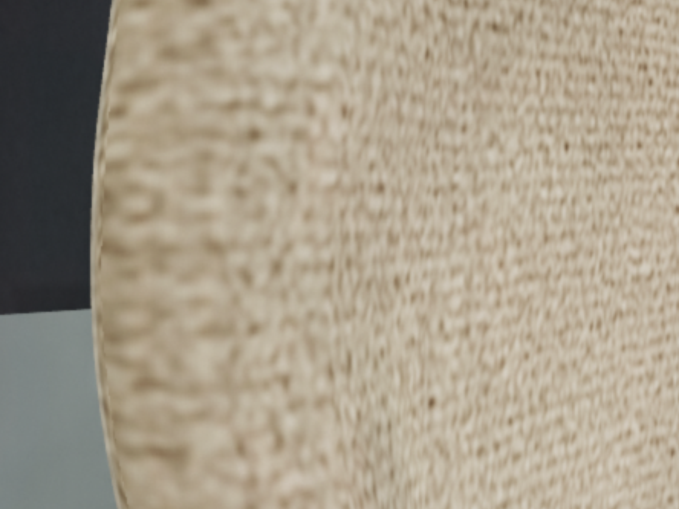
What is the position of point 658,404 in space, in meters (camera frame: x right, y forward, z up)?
(0.051, 0.183, -0.024)

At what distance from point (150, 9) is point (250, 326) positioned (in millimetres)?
30

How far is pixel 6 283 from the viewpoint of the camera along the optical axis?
43.4 cm

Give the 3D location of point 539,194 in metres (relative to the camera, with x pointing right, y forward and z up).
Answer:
(0.027, 0.155, 0.008)

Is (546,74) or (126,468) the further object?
(546,74)

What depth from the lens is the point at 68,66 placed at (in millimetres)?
474

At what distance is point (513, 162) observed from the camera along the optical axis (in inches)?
5.86

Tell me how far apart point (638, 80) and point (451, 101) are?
0.189ft

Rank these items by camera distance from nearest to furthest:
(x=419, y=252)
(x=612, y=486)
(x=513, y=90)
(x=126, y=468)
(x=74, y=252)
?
(x=126, y=468), (x=419, y=252), (x=513, y=90), (x=612, y=486), (x=74, y=252)

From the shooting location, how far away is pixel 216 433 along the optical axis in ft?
0.311

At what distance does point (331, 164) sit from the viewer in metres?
0.108

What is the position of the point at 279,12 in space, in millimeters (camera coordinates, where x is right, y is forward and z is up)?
(-6, 105, 23)

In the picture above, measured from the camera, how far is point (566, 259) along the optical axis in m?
0.161

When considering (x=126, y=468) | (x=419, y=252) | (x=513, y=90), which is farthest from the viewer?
(x=513, y=90)

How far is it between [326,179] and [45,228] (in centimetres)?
36.9

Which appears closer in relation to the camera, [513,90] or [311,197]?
[311,197]

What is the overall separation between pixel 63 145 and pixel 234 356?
0.391 metres

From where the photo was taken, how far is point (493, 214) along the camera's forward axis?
0.474 feet

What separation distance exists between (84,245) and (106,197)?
39.4 centimetres

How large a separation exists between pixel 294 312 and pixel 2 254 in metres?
0.351

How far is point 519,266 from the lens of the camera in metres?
0.150

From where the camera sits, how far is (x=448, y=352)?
0.136m

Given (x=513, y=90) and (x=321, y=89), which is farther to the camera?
(x=513, y=90)
